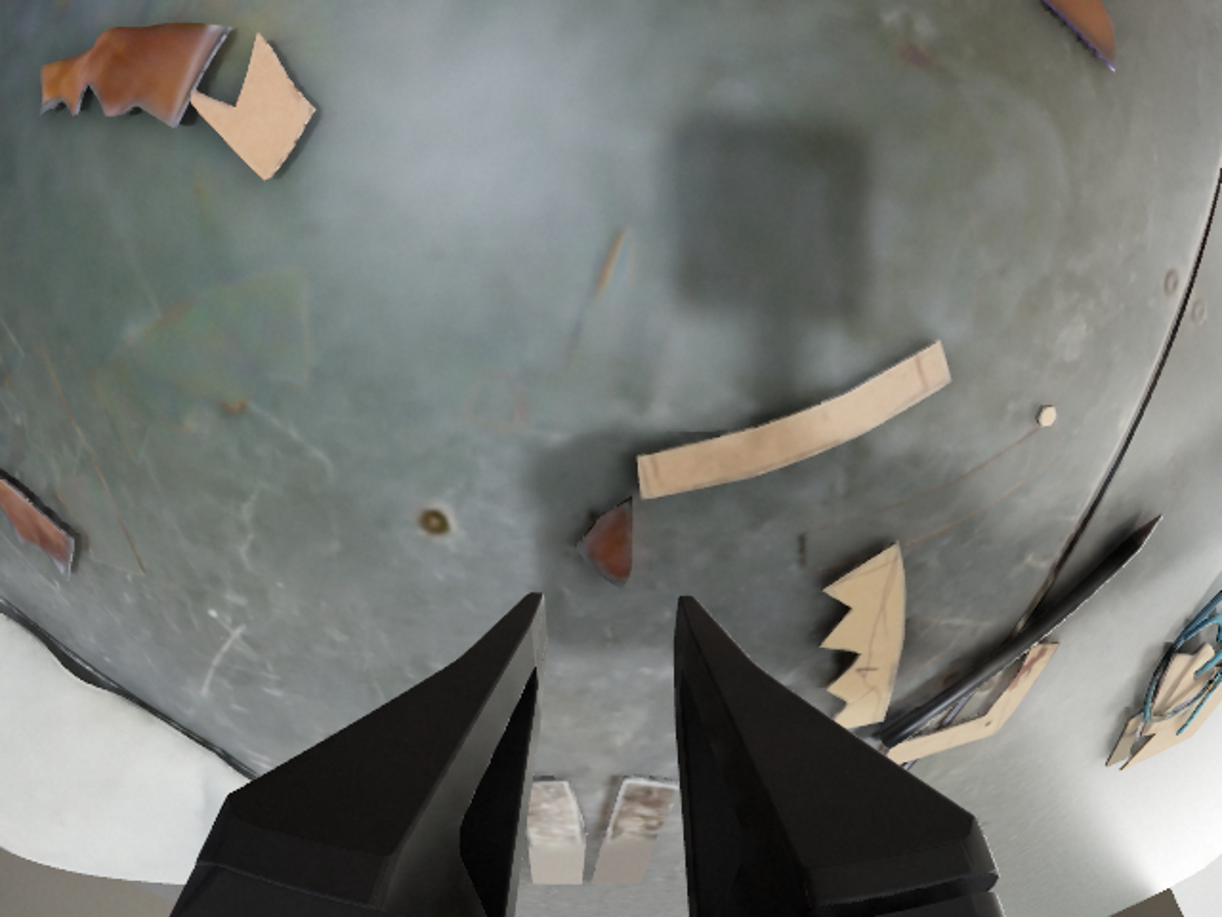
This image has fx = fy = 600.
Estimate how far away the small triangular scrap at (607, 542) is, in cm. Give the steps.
Actual size: about 1.5 cm
Endpoints: (576, 542), (632, 542)
Apparent size = 632 - 576 = 56 px
Depth = focal length * actual size / apparent size = 600 * 1.5 / 56 = 16.1 cm
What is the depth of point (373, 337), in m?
0.136
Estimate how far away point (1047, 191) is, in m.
0.116
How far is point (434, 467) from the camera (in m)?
0.152
